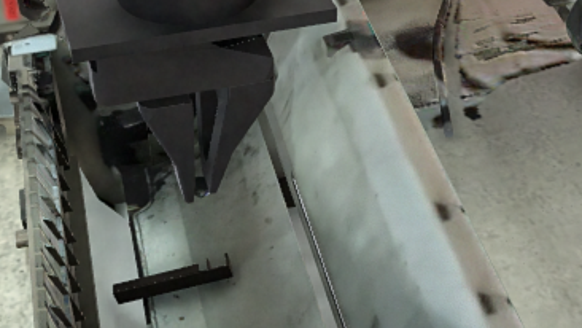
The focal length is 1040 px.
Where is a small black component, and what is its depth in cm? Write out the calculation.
Position in the image: (170, 281)
Endpoints: (114, 296), (231, 264)
Apparent size = √((231 − 114)² + (296 − 264)²) = 121 px
Actual size ≈ 6.5 cm
Depth = focal length × actual size ÷ apparent size = 1040 × 6.5 ÷ 121 = 55.9 cm
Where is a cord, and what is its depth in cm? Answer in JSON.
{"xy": [438, 43], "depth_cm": 78.0}
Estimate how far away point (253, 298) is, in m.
0.537
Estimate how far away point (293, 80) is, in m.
0.552
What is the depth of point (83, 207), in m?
0.562
